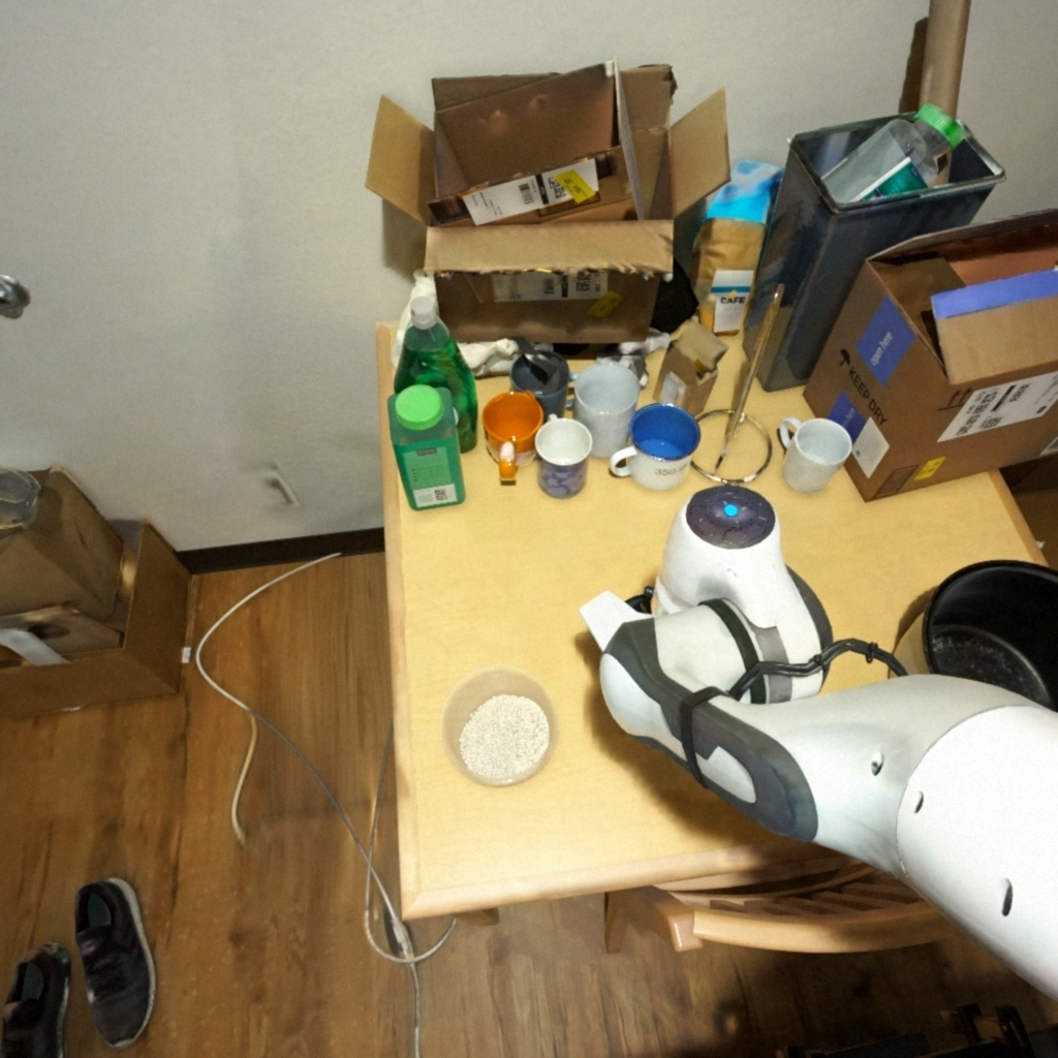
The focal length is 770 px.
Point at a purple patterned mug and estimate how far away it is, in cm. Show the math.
Pixel: (557, 448)
Edges: (563, 418), (563, 499)
Apparent span = 499 - 418 = 81 px
True span: about 11.6 cm
Depth = focal length * true span / apparent span = 770 * 11.6 / 81 = 110.3 cm
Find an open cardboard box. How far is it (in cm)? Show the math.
Pixel: (529, 255)
Edges: (383, 199), (703, 199)
Apparent span = 703 - 383 = 320 px
True span: about 38.1 cm
Depth = focal length * true span / apparent span = 770 * 38.1 / 320 = 91.7 cm
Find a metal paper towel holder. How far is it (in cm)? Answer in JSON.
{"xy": [739, 413], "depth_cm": 110.0}
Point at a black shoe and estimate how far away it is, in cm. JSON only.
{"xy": [120, 995], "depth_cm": 142.8}
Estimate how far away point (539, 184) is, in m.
0.88
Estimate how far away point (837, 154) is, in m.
1.00
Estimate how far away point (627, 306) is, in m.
1.07
